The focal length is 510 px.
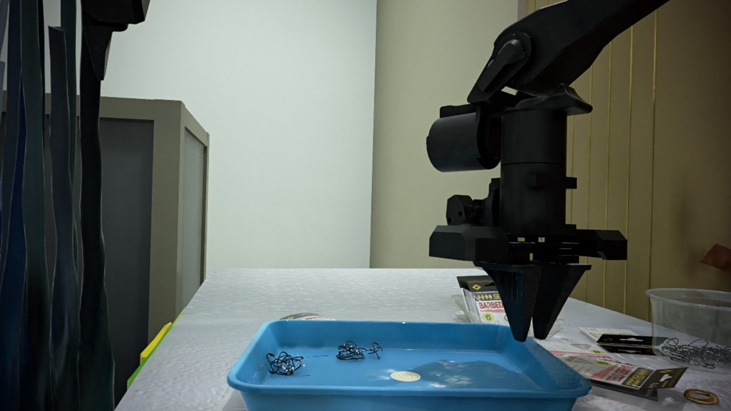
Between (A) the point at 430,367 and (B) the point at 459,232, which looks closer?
(B) the point at 459,232

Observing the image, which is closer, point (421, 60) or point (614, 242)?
point (614, 242)

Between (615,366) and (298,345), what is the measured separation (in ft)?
1.035

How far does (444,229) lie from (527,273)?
0.252 feet

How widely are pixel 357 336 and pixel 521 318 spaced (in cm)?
19.1

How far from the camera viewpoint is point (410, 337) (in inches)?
22.17

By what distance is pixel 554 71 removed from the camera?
44.2 centimetres

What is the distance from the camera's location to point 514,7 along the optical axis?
140.5cm

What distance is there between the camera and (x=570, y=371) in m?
0.412

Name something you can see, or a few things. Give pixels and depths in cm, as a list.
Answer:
- hook packet [605, 334]: 58.2 cm
- rubber band [693, 390]: 45.0 cm

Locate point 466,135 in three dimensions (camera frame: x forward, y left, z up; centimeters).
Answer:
(48.6, -9.5, 6.6)

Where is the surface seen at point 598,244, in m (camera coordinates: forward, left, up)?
(0.465, -0.211, -0.035)

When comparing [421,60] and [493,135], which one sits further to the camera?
[421,60]

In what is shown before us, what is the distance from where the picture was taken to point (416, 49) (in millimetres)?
2266

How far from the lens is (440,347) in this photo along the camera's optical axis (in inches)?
22.04

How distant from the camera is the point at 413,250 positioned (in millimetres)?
2220

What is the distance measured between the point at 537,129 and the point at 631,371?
0.236 meters

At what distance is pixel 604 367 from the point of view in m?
0.475
